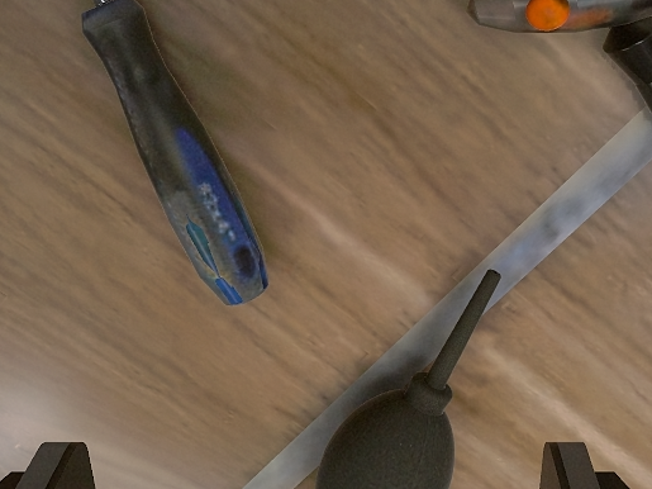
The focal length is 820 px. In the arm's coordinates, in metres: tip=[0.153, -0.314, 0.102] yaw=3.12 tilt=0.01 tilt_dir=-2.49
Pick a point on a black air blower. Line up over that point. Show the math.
Black air blower: at (380, 454)
Where the gripper would land: (349, 160)
Gap right in the picture ≈ 0.012 m
Gap up in the picture ≈ -0.104 m
Picture right, in the arm's axes = (cos(yaw), sin(yaw)) = (cos(3.12), sin(3.12)) = (-1.000, 0.022)
Picture up, in the arm's axes = (-sin(yaw), cos(yaw)) = (-0.022, -1.000)
Move = gap right × picture right + gap up × picture up = 0.012 × (-1.000, 0.022) + (-0.104) × (-0.022, -1.000) = (-0.010, 0.104) m
Target = tip + move = (0.153, -0.314) + (-0.010, 0.104) = (0.143, -0.210) m
Length of the move = √((-0.010)² + 0.104²) = 0.104 m
Lined up already (within 0.02 m)? 0.104 ≥ 0.02, so no
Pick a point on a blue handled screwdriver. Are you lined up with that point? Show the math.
Blue handled screwdriver: at (213, 243)
Where the gripper would land: (349, 160)
Gap right in the picture ≈ -0.049 m
Gap up in the picture ≈ -0.022 m
Picture right, in the arm's axes = (cos(yaw), sin(yaw)) = (cos(3.12), sin(3.12)) = (-1.000, 0.022)
Picture up, in the arm's axes = (-sin(yaw), cos(yaw)) = (-0.022, -1.000)
Move = gap right × picture right + gap up × picture up = -0.049 × (-1.000, 0.022) + (-0.022) × (-0.022, -1.000) = (0.049, 0.021) m
Target = tip + move = (0.153, -0.314) + (0.049, 0.021) = (0.202, -0.293) m
Length of the move = √(0.049² + 0.021²) = 0.053 m
Lined up (within 0.02 m)? 0.053 ≥ 0.02, so no
